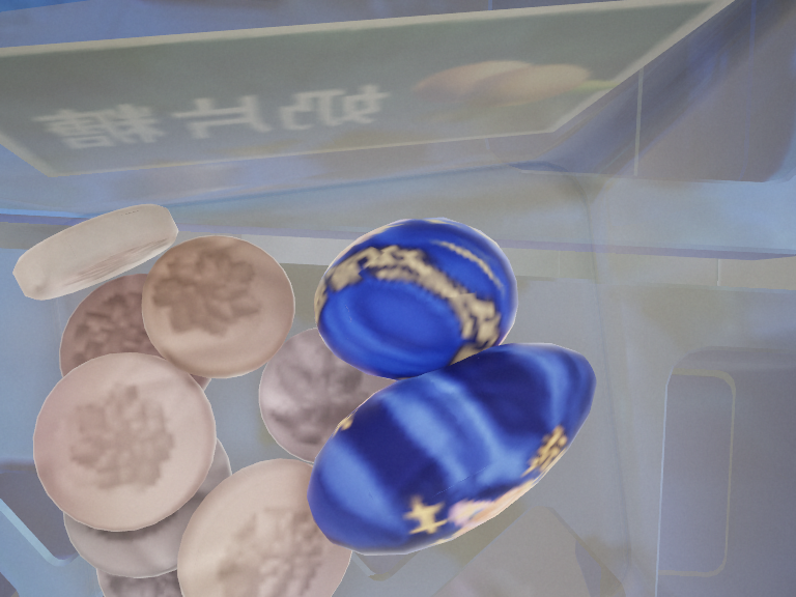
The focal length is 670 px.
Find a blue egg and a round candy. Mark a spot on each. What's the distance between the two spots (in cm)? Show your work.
Blue egg: at (426, 473), depth ≈ 14.7 cm
Round candy: at (88, 248), depth ≈ 16.0 cm
Offset in the image plane ≈ 9.5 cm
Depth offset = 16.0 - 14.7 = 1.3 cm
Distance = √(offset in the image plane² + depth offset²) = √(9.5² + 1.3²) = 9.6 cm
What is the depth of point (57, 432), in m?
0.174
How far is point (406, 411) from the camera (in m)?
0.152
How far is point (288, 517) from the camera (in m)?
0.182
